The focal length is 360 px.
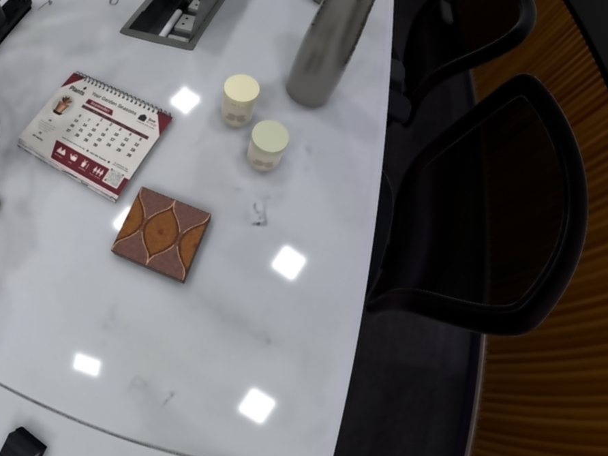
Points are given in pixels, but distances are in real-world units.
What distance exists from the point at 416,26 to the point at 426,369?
1.24 meters

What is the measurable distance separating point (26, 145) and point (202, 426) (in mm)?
473

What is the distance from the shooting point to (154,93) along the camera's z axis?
1.681 ft

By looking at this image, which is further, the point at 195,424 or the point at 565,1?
the point at 565,1

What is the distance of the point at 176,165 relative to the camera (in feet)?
1.60

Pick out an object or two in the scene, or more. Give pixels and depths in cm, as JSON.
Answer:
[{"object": "gray thermos bottle", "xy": [341, 7], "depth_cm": 39.2}, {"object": "chair", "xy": [517, 234], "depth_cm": 51.6}, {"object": "brown patterned box", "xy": [159, 247], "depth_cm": 42.4}]

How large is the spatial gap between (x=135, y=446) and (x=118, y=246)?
0.26 metres

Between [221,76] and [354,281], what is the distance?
0.40 metres

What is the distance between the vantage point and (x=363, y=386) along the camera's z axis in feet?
3.92

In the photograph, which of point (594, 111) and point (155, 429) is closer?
point (155, 429)

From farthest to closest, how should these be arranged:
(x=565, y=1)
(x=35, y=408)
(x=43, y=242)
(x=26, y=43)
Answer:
(x=565, y=1) → (x=26, y=43) → (x=43, y=242) → (x=35, y=408)

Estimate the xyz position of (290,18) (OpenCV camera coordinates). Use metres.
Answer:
(-0.024, -0.427, 0.646)

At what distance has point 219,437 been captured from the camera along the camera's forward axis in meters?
0.39

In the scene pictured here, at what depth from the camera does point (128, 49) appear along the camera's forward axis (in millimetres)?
525

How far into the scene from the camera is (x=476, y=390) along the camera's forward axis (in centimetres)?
122.0

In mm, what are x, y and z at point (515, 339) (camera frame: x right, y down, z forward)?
(787, 417, 1131)

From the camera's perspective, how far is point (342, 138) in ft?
1.90

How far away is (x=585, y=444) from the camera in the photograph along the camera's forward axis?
68.1 centimetres
